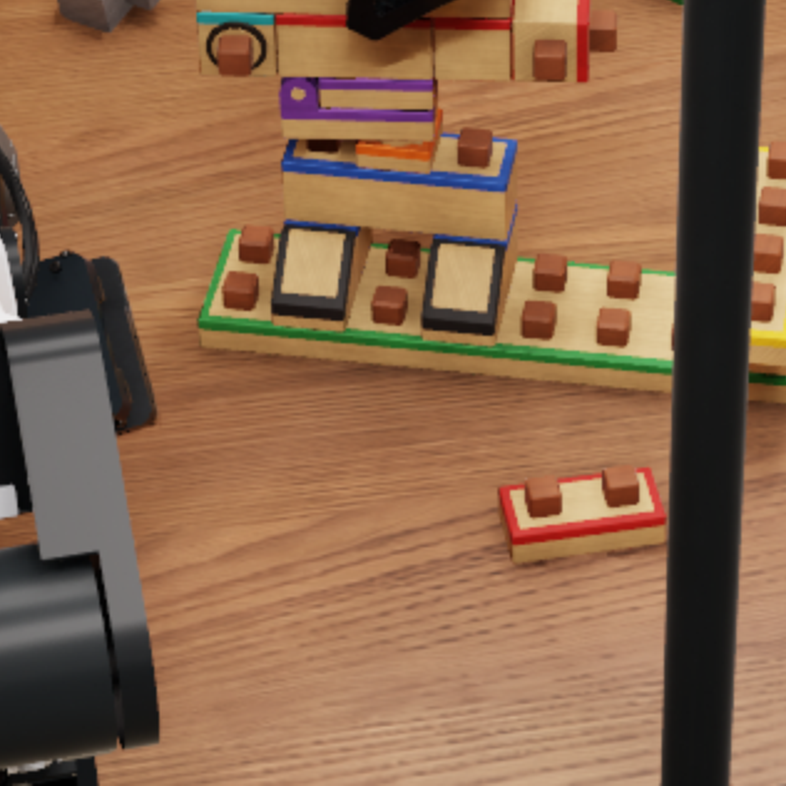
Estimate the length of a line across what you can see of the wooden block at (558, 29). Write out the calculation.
Actual span ≈ 4.4 cm
Edge pixels: (512, 29), (616, 29)
Apparent span = 616 - 512 = 104 px
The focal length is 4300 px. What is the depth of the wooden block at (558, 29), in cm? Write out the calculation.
Depth = focal length * actual span / apparent span = 4300 * 4.4 / 104 = 181.9 cm
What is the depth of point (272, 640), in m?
1.696
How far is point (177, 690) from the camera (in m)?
1.672
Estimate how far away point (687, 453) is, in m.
1.402
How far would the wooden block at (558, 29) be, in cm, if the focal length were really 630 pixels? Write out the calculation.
Depth = focal length * actual span / apparent span = 630 * 4.4 / 104 = 26.7 cm
